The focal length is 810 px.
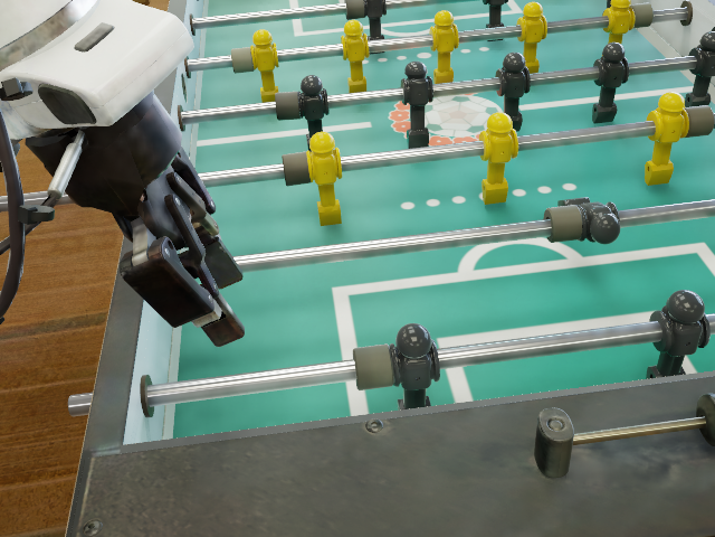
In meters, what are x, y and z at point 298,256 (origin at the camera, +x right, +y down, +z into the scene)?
(-0.051, -0.010, 0.710)

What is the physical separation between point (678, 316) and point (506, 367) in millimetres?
159

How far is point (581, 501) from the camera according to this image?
0.456 m

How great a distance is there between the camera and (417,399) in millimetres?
624

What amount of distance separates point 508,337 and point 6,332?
1.546 m

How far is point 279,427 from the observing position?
515 mm

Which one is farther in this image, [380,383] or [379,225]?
[379,225]

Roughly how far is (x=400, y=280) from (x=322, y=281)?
3.08 inches

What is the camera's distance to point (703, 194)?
0.890 m

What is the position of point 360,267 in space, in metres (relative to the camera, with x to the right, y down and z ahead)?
(0.003, -0.001, 0.823)

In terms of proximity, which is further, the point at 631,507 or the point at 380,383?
the point at 380,383

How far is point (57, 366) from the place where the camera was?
182.5 cm

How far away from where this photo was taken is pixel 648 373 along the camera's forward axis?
654 mm

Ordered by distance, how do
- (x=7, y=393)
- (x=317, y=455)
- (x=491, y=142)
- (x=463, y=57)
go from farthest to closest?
(x=7, y=393) > (x=463, y=57) > (x=491, y=142) > (x=317, y=455)

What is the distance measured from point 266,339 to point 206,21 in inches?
24.35

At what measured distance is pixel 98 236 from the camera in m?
2.226

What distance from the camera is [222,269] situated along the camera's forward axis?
1.849 ft
